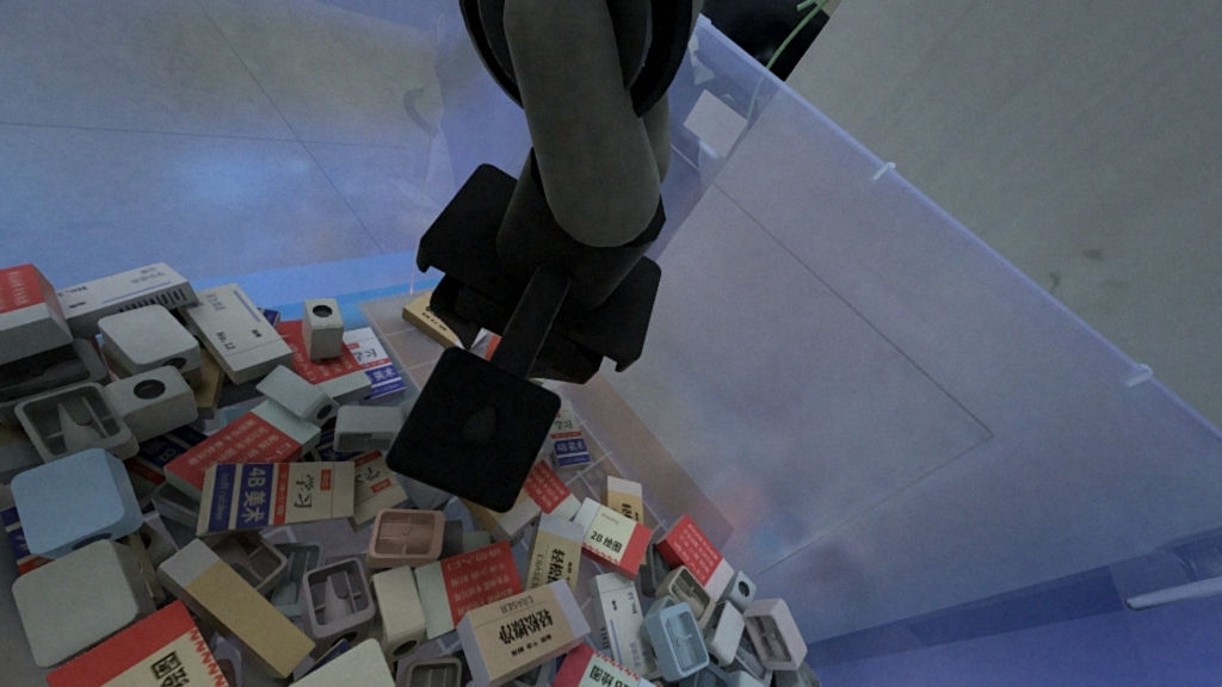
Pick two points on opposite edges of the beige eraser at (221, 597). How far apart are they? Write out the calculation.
True size ≈ 5.1 cm
Edges: (173, 555), (298, 664)
Size in pixels = sqrt((298 - 173)^2 + (664 - 555)^2) = 166 px
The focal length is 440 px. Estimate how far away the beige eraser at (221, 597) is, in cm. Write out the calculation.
Distance = focal length * true size / size in pixels = 440 * 5.1 / 166 = 13.5 cm
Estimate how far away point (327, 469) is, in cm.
18.8
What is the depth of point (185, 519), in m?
0.17
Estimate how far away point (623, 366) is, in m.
0.20
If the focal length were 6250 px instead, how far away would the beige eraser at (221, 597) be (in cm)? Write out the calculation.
Distance = focal length * true size / size in pixels = 6250 * 5.1 / 166 = 192.0 cm
